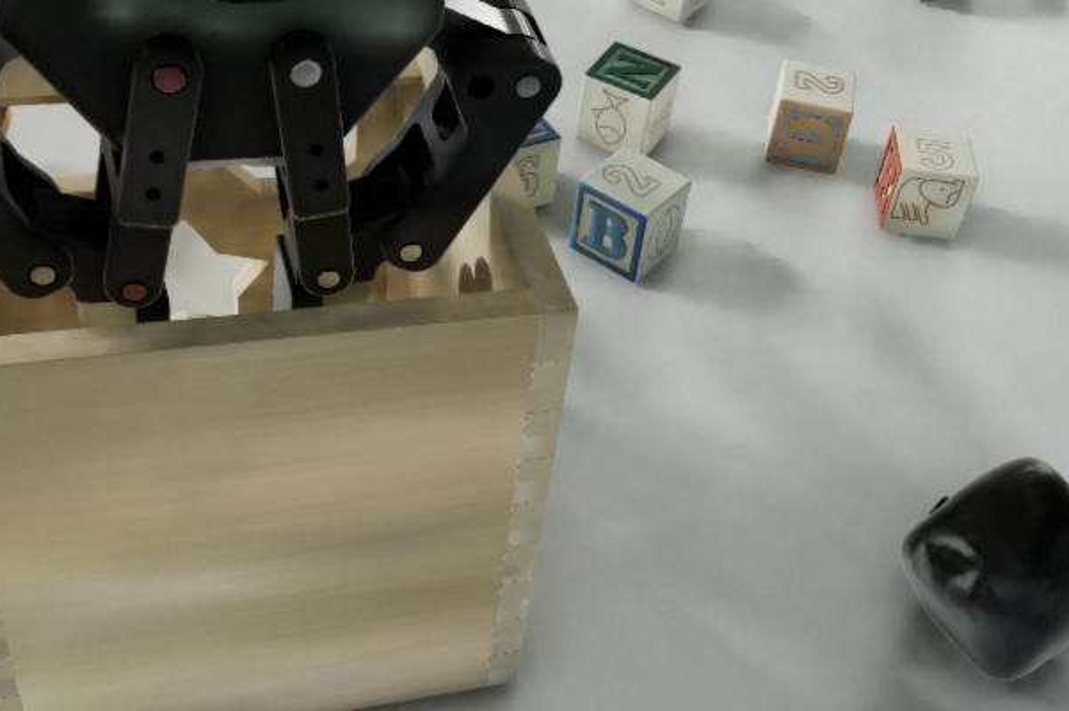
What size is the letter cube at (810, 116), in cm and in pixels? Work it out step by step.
True size: about 4.2 cm
Edge pixels: (800, 168), (821, 66)
Size in the image = sqrt((821 - 800)^2 + (168 - 66)^2) = 104 px
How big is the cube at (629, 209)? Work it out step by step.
True size: about 4.2 cm
Edge pixels: (600, 264), (655, 161)
Size in the image = sqrt((655 - 600)^2 + (264 - 161)^2) = 117 px
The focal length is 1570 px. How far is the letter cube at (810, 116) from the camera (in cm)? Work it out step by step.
Distance = focal length * true size / size in the image = 1570 * 4.2 / 104 = 63.4 cm
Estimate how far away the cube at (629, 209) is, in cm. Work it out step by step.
Distance = focal length * true size / size in the image = 1570 * 4.2 / 117 = 56.4 cm
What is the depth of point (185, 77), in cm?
29.2
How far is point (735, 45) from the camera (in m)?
0.692
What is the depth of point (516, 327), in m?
0.342
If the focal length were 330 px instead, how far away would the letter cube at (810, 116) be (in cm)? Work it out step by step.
Distance = focal length * true size / size in the image = 330 * 4.2 / 104 = 13.3 cm
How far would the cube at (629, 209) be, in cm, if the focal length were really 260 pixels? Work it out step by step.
Distance = focal length * true size / size in the image = 260 * 4.2 / 117 = 9.3 cm
